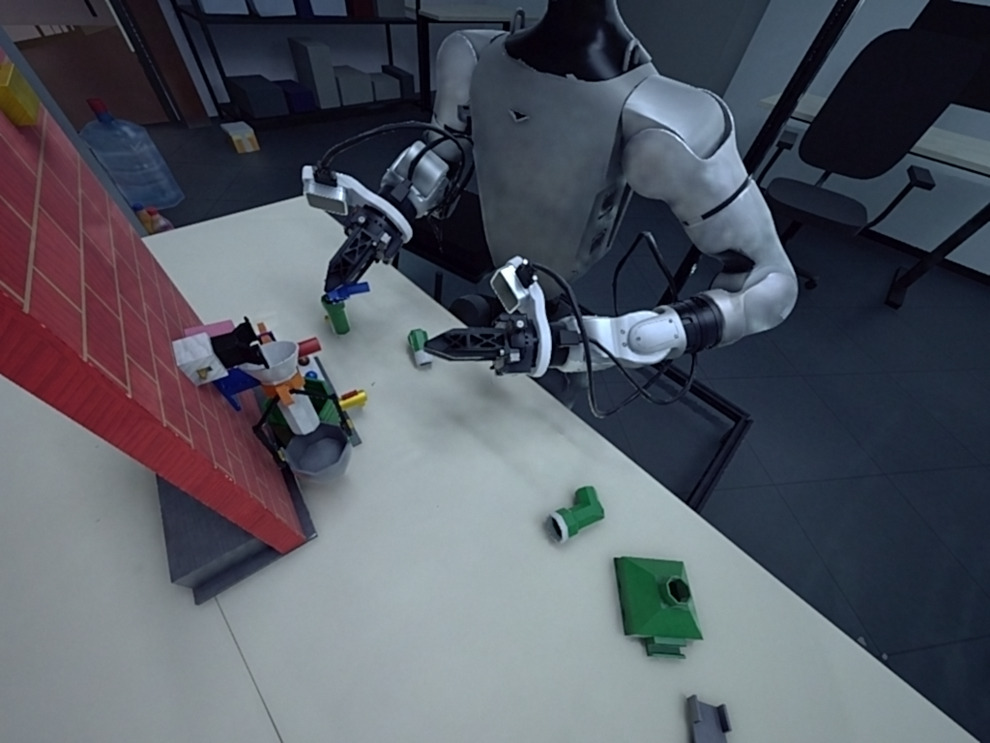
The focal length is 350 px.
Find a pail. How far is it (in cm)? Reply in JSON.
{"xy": [332, 452], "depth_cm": 34.4}
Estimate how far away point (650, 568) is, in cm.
32.6
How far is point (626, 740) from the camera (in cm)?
27.5
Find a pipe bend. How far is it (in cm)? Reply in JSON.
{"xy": [564, 519], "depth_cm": 34.7}
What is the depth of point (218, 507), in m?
0.230
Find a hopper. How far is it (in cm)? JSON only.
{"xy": [662, 635], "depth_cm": 30.4}
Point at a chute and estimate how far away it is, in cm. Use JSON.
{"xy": [715, 719], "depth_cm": 28.4}
